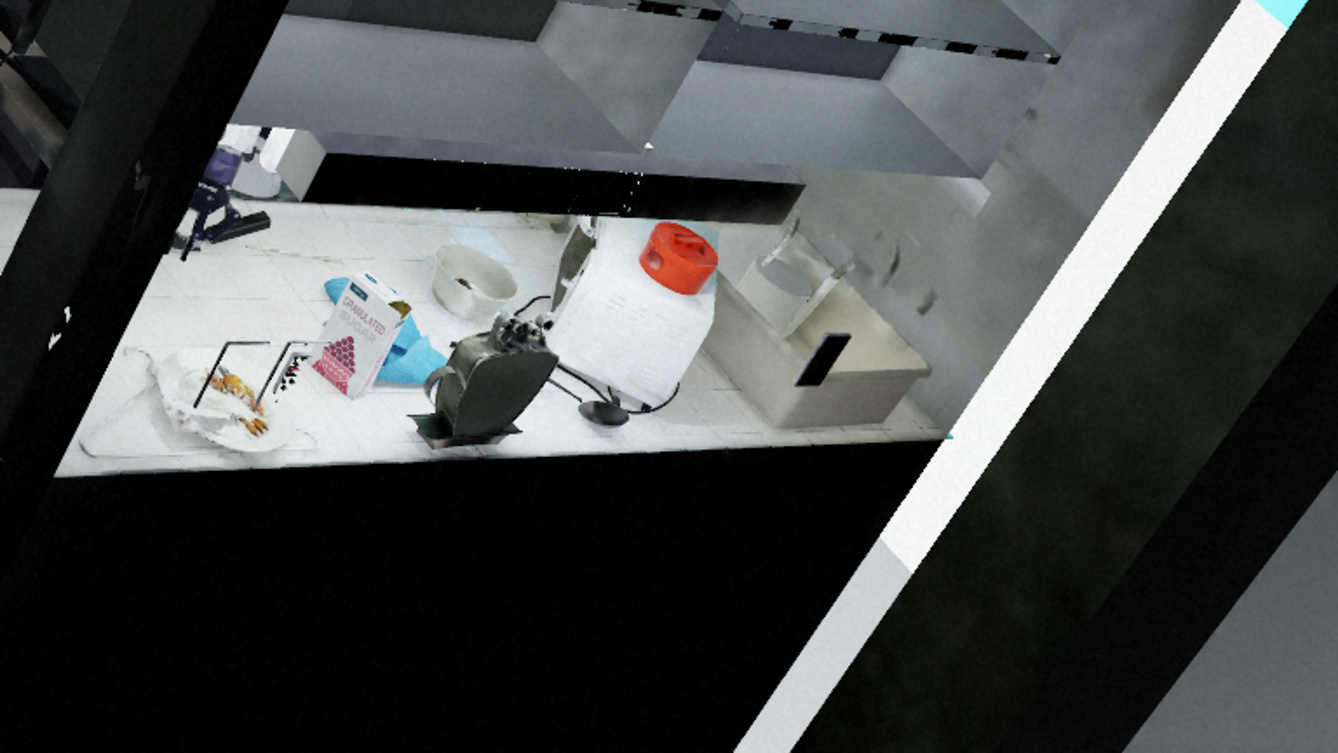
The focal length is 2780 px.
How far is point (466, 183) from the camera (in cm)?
372.8
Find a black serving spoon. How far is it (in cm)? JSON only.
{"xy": [612, 412], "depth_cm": 443.7}
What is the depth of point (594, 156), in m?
3.917
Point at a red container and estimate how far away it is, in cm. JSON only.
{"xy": [673, 244], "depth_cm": 446.9}
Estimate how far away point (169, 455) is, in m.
3.774
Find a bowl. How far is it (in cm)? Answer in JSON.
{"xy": [457, 269], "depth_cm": 456.4}
